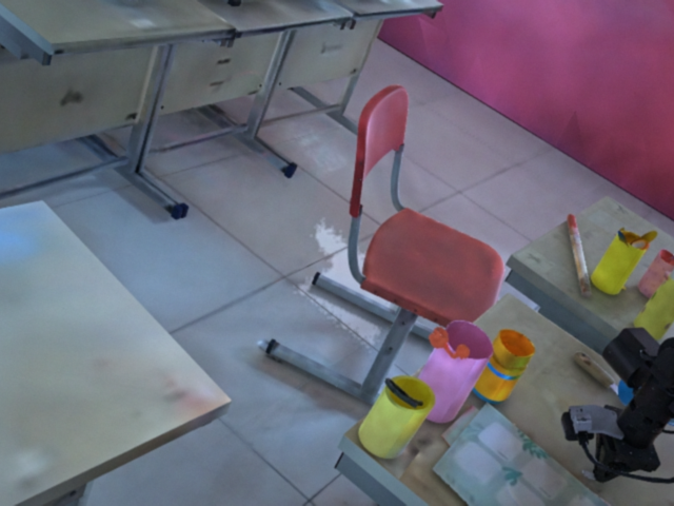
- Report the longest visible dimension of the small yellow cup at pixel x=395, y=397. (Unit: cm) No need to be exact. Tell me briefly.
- 12 cm or so.
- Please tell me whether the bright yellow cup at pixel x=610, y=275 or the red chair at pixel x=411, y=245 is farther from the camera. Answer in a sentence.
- I'd go with the red chair.
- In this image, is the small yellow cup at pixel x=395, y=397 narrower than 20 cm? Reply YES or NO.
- YES
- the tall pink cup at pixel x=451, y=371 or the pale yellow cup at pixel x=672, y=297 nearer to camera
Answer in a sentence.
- That would be the tall pink cup.
